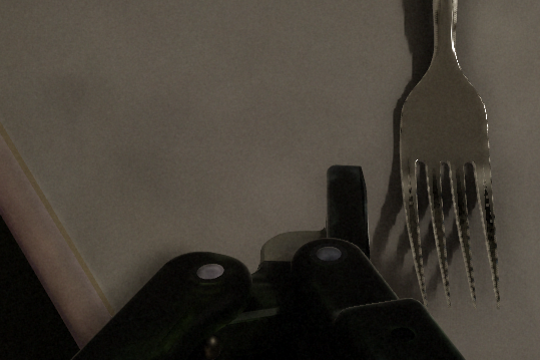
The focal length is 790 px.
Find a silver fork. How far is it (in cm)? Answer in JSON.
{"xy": [461, 126], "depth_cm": 22.0}
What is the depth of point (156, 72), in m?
0.225
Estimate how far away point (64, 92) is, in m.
0.223
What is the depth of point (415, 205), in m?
0.209
